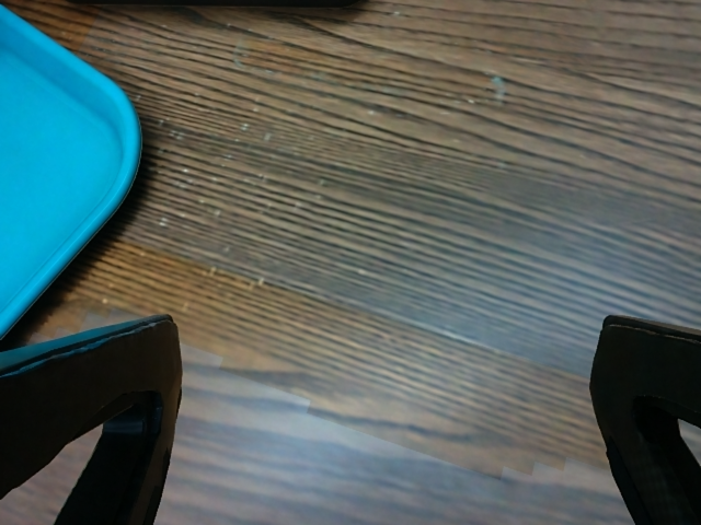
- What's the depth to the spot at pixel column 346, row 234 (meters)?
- roughly 0.240 m
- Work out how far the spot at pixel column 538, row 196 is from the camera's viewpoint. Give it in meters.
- roughly 0.235 m
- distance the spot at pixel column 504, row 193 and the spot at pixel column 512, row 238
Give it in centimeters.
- roughly 2.1 cm
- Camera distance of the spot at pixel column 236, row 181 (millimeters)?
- roughly 255 mm
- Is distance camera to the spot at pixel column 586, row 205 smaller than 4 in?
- nope
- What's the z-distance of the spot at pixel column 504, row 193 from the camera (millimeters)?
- roughly 237 mm
